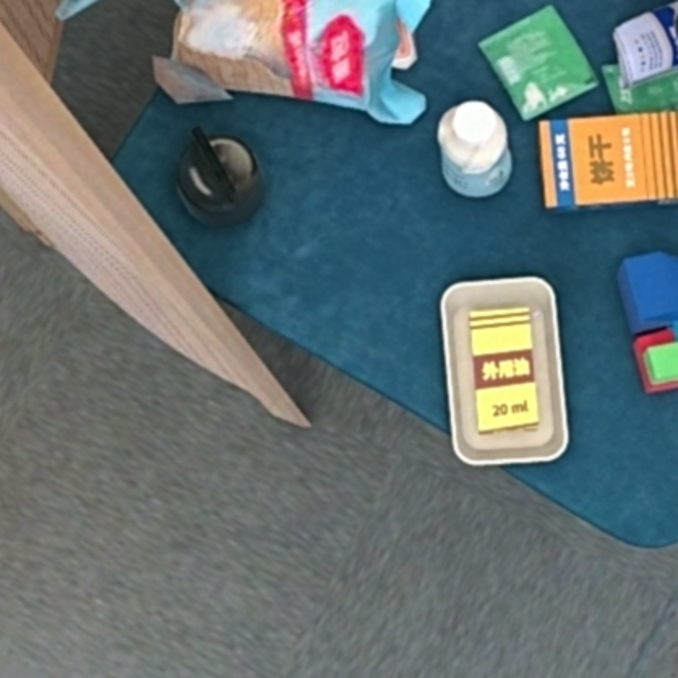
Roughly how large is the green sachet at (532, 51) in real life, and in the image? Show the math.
True size: about 9.8 cm
Endpoints: (516, 22), (560, 103)
Size in pixels = sqrt((560 - 516)^2 + (103 - 22)^2) = 92 px
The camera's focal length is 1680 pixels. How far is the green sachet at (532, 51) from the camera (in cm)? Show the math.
Depth = focal length * true size / size in pixels = 1680 * 9.8 / 92 = 179.0 cm
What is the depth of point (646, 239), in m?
1.708
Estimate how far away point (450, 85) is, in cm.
172.6
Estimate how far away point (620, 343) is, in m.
1.688
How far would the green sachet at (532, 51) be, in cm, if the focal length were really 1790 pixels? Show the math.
Depth = focal length * true size / size in pixels = 1790 * 9.8 / 92 = 190.7 cm
